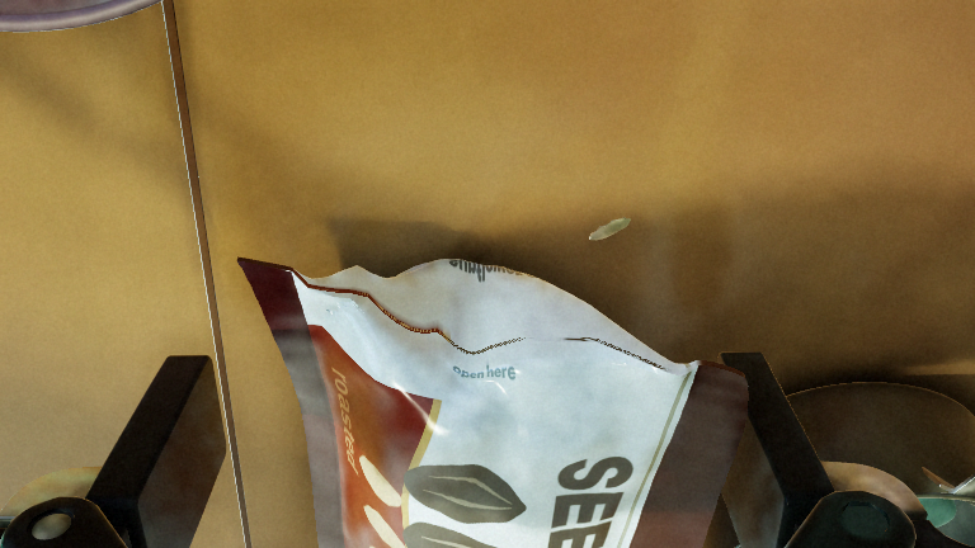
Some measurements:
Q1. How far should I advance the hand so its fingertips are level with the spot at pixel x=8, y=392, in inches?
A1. 0.2 inches.

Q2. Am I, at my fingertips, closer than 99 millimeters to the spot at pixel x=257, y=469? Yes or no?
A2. Yes.

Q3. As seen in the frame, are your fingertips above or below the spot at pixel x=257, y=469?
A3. Above.

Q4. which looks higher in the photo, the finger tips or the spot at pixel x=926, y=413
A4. The finger tips.

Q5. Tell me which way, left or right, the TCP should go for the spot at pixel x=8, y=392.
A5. Left.

